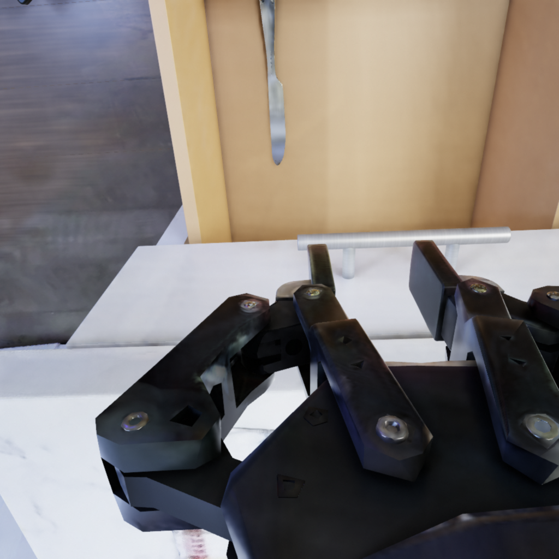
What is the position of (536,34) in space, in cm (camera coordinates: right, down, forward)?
(26.6, -25.4, 44.7)

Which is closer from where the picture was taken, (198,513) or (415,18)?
(198,513)

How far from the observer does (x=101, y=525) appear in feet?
0.85

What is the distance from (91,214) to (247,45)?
772mm

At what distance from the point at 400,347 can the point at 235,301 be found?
133mm

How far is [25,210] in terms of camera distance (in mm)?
1135

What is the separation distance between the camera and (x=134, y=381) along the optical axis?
215 millimetres

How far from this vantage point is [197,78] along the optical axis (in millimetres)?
454

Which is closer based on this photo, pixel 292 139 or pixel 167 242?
pixel 167 242

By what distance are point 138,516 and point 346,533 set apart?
4.6cm

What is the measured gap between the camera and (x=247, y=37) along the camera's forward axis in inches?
20.51

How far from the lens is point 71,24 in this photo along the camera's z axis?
92.5 centimetres

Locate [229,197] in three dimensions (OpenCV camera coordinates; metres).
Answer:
(-0.073, -0.118, 0.619)

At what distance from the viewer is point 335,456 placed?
0.253 feet

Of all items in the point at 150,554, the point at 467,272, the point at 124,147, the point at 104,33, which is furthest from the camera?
the point at 124,147

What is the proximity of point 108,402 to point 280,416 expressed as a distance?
84 mm

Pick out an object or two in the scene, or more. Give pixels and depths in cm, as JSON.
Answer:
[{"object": "knife", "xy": [273, 101], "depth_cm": 55.3}]

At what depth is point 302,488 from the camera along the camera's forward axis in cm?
7.1
